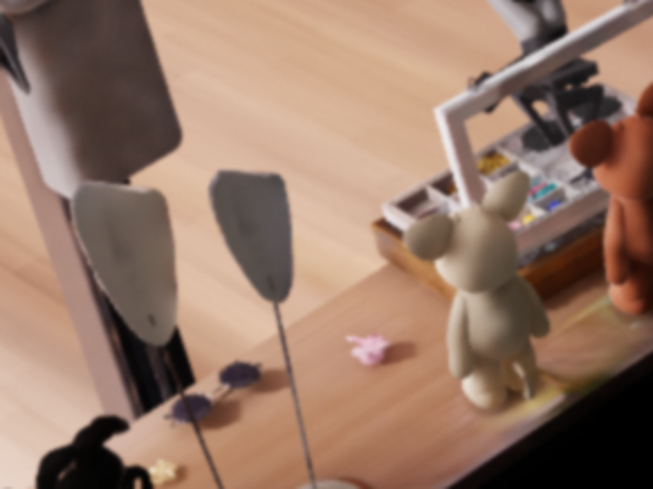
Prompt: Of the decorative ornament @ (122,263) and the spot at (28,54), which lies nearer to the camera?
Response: the decorative ornament @ (122,263)

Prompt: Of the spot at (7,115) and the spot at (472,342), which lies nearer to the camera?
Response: the spot at (472,342)

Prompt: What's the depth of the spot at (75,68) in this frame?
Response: approximately 12.6 feet

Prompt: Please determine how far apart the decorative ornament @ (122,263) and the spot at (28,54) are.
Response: approximately 2.4 feet

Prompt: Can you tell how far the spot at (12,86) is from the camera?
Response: approximately 12.7 feet

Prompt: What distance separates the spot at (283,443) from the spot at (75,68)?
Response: approximately 1.9 feet

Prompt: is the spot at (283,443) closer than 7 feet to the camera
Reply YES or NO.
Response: NO

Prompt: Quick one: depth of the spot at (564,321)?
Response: approximately 11.7 feet

